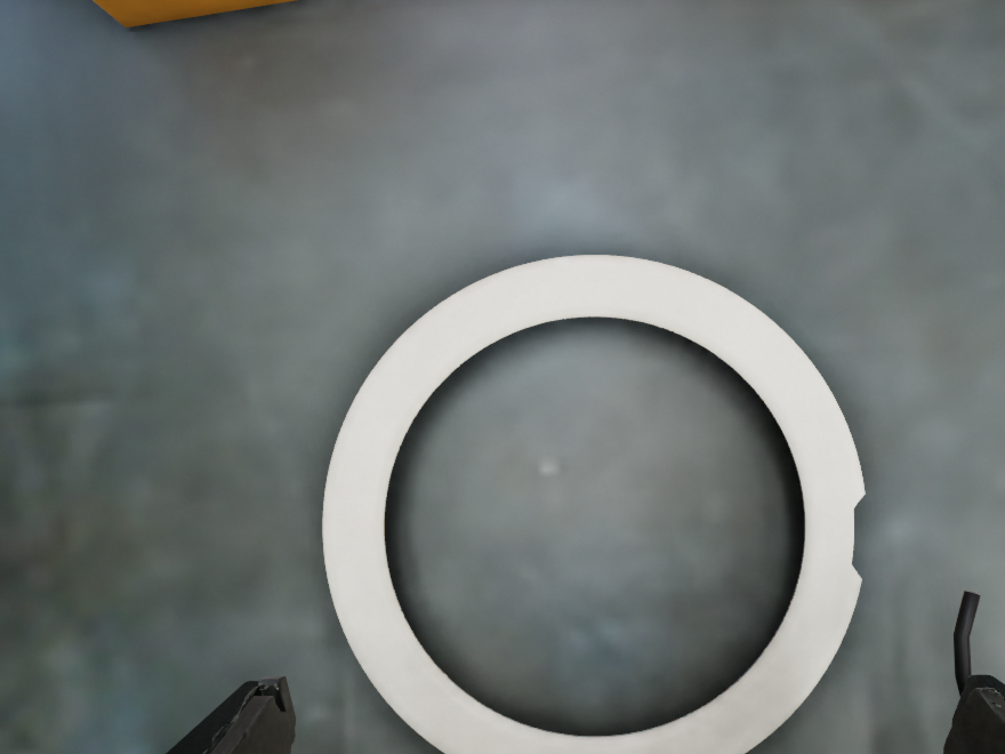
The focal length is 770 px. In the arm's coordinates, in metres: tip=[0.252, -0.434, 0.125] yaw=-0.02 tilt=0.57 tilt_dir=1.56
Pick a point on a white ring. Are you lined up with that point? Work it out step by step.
White ring: pixel (483, 728)
Spot straight below the gripper: (608, 652)
Gap right in the picture ≈ -0.020 m
Gap up in the picture ≈ -0.009 m
Picture right, in the arm's axes = (cos(yaw), sin(yaw)) = (cos(-0.02), sin(-0.02)) = (1.000, -0.020)
Picture up, in the arm's axes = (-sin(yaw), cos(yaw)) = (0.020, 1.000)
Move = gap right × picture right + gap up × picture up = -0.020 × (1.000, -0.020) + (-0.009) × (0.020, 1.000) = (-0.020, -0.009) m
Goal = tip + move = (0.252, -0.434) + (-0.020, -0.009) = (0.232, -0.443) m
Distance to move = √((-0.020)² + (-0.009)²) = 0.022 m
Lined up (within 0.02 m)? 0.022 ≥ 0.02, so no
